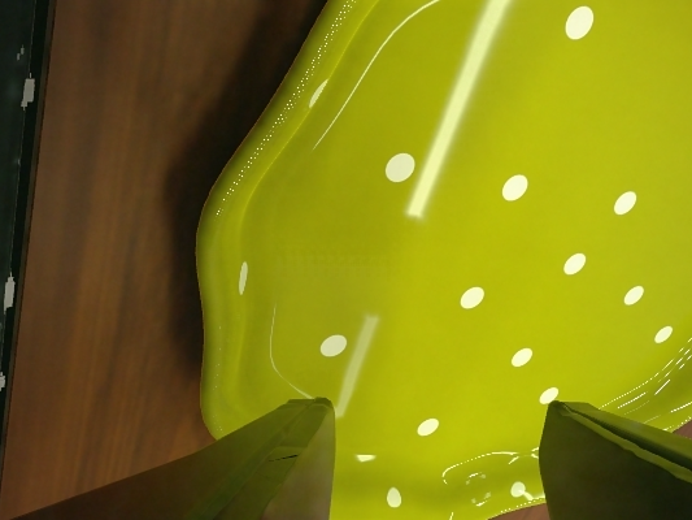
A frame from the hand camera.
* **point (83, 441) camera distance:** 6.7 inches
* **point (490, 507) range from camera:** 8.7 inches
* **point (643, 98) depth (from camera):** 6.4 inches
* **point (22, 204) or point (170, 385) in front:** point (22, 204)
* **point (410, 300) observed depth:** 6.8 inches
